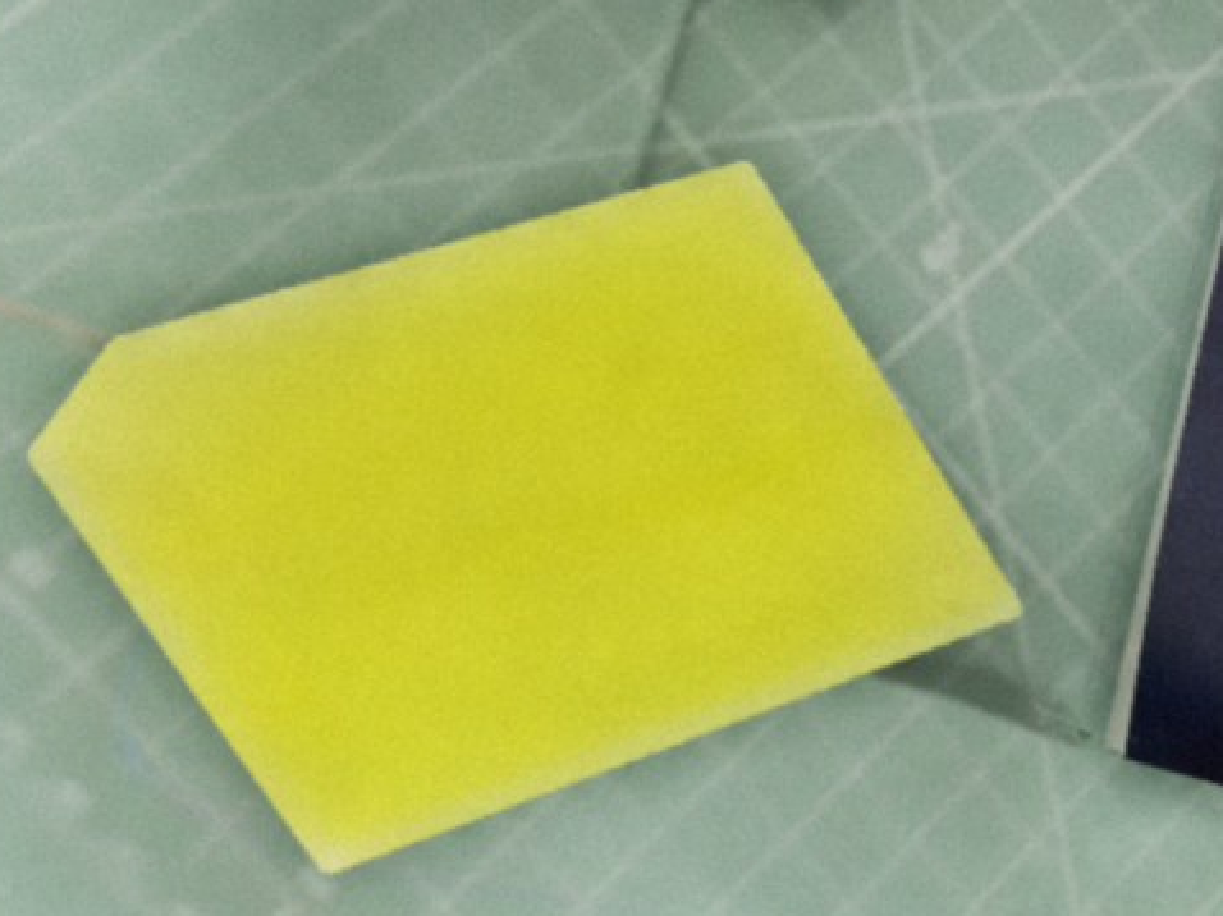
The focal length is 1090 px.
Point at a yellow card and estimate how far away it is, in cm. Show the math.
Pixel: (694, 474)
Endpoints: (151, 632), (872, 362)
Apparent size = √((872 − 151)² + (632 − 362)²) = 770 px
Physical size ≈ 9.8 cm
Depth = focal length × physical size / apparent size = 1090 × 9.8 / 770 = 13.9 cm
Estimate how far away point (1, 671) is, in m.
0.13
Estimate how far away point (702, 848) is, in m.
0.14
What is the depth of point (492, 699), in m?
0.14
